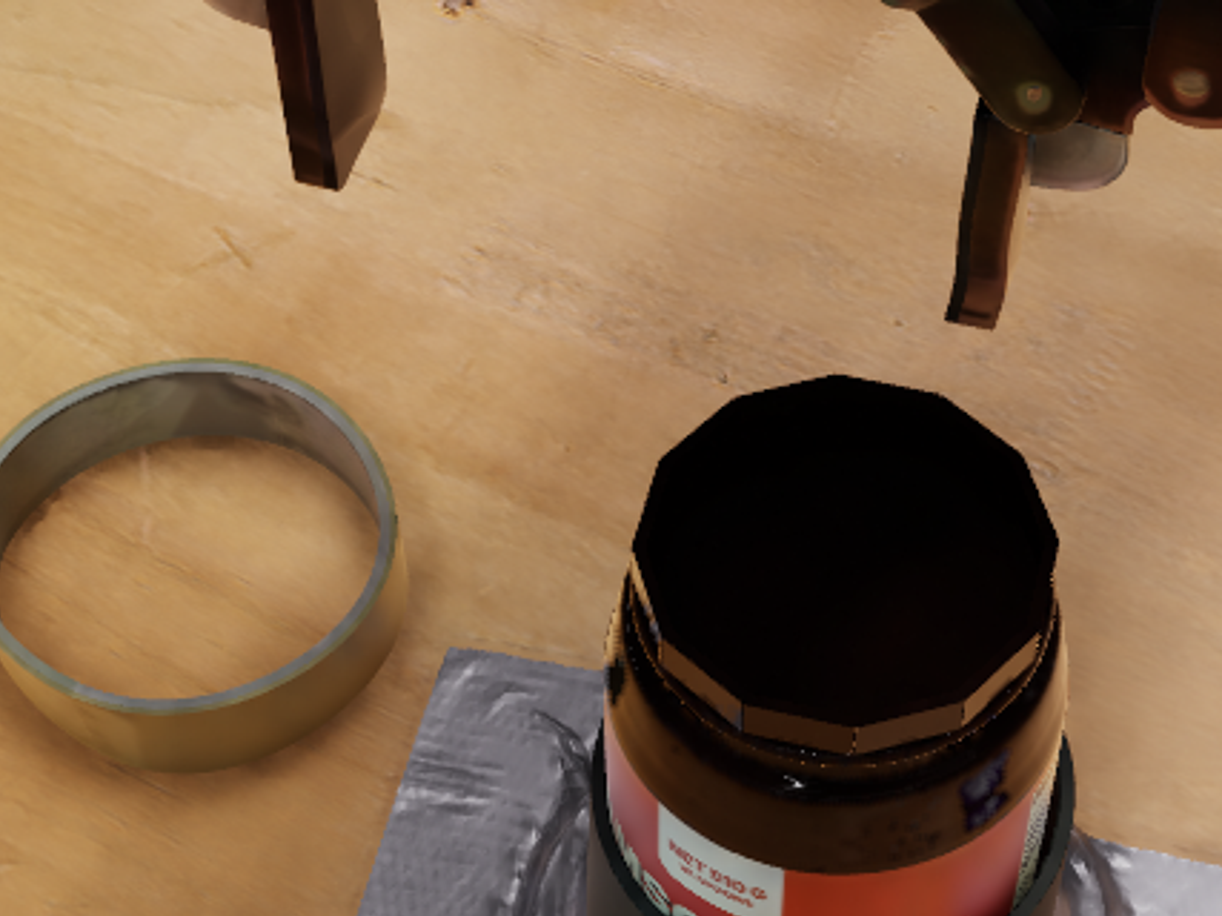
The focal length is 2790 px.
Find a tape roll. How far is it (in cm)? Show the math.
Pixel: (224, 402)
Edges: (68, 732), (240, 361)
Apparent size = sqrt((240 - 68)^2 + (732 - 361)^2) = 409 px
Physical size: about 8.2 cm
Distance from the camera = focal length * physical size / apparent size = 2790 * 8.2 / 409 = 55.9 cm
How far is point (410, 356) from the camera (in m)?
0.58
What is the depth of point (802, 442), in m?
0.41
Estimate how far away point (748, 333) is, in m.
0.59
